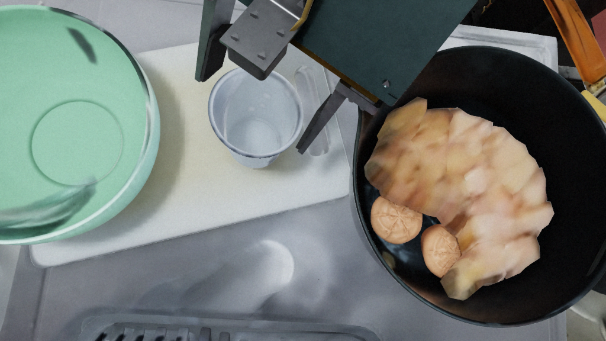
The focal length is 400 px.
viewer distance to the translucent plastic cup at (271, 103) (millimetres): 350
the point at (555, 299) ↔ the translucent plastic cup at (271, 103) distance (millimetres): 273
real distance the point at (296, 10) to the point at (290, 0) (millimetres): 5
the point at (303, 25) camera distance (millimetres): 204
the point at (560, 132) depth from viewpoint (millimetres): 354
